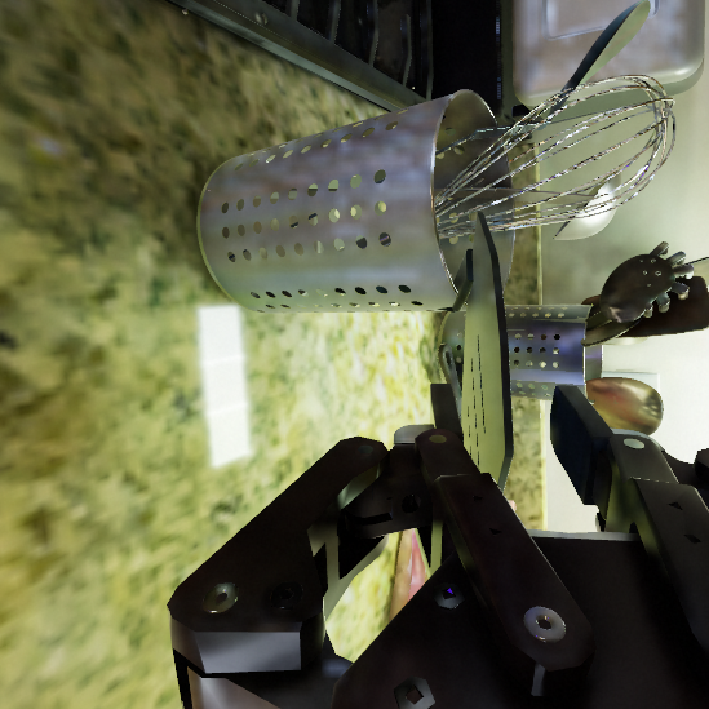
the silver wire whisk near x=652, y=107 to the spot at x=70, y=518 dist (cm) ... 41
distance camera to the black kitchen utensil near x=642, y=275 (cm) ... 45
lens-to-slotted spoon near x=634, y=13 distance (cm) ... 25
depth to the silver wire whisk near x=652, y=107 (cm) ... 26
